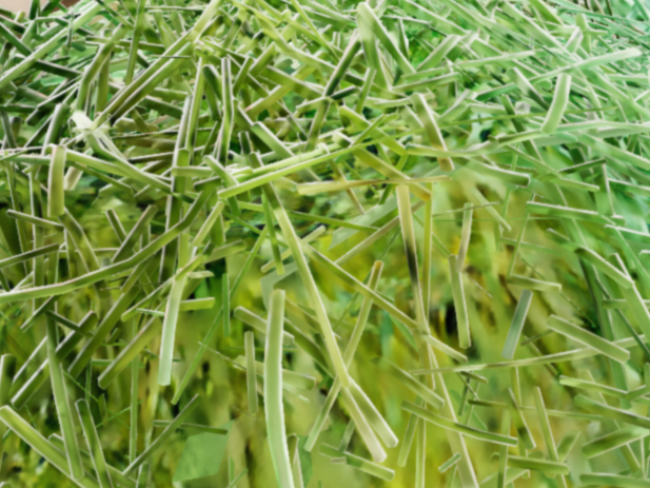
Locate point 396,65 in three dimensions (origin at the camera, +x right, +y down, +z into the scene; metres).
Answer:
(0.039, -0.097, 0.580)

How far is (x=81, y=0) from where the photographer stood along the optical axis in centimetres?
61.9

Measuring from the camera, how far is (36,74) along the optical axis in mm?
650

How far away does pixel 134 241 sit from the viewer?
1.734 ft

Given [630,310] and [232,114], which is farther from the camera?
[630,310]

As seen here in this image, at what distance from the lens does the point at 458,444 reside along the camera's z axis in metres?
0.536

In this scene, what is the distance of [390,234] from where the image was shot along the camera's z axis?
0.554 m

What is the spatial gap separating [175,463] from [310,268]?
0.122m

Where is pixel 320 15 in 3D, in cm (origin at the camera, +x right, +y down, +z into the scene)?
(-0.2, -12.8, 59.4)

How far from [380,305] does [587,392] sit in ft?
0.434

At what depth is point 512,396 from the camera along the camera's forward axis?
1.852ft

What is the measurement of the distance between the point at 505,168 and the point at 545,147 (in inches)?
1.45

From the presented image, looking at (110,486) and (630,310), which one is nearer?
(110,486)

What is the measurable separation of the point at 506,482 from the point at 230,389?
156 mm

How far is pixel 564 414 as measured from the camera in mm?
568

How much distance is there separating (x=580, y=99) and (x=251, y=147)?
0.246 meters

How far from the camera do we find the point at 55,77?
23.92 inches

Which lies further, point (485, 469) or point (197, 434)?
point (485, 469)

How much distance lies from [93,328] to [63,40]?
0.550ft

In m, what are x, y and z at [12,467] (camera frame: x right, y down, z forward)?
(-0.166, 0.119, 0.555)

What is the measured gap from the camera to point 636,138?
61.7 centimetres
